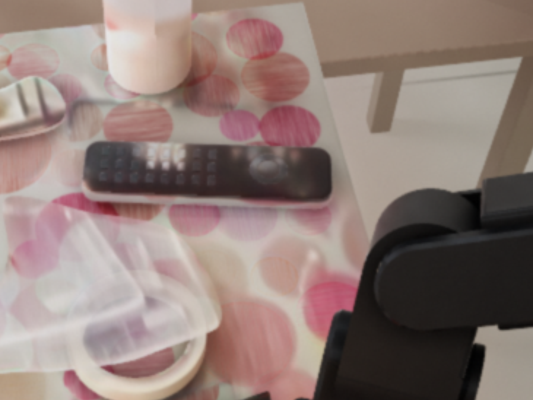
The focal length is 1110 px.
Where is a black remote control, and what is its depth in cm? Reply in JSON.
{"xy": [120, 172], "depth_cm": 86.9}
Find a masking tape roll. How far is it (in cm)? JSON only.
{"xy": [159, 391], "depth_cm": 76.5}
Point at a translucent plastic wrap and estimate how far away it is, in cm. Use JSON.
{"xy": [101, 286], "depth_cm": 80.7}
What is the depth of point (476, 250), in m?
0.489
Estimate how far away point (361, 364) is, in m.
0.535
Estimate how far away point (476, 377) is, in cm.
53.3
